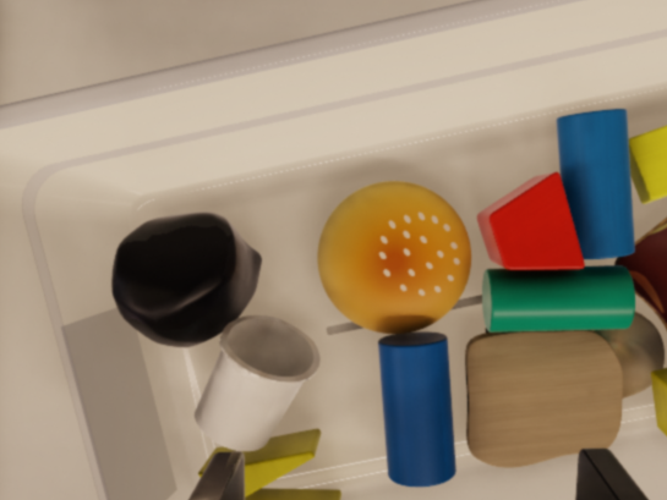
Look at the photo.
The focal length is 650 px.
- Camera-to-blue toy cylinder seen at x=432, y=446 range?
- Roughly 27.0cm.
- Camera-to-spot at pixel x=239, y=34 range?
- Roughly 29.9cm.
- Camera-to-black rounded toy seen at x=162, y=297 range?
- Roughly 24.8cm.
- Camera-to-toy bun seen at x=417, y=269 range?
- Roughly 27.8cm.
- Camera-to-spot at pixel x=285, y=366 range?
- Roughly 29.8cm.
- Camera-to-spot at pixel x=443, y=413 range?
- Roughly 27.3cm.
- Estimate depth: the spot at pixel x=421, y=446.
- The spot at pixel x=421, y=446 sits about 27.0cm away.
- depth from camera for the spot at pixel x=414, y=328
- Roughly 28.7cm from the viewpoint.
